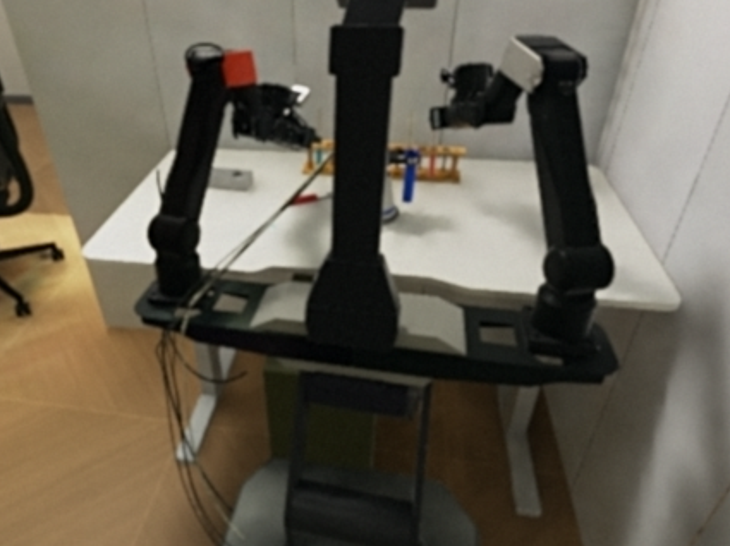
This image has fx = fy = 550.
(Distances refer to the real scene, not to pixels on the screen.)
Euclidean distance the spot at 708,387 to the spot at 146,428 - 5 feet
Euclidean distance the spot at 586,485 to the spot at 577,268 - 3 feet
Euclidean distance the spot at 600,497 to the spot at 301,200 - 3 feet
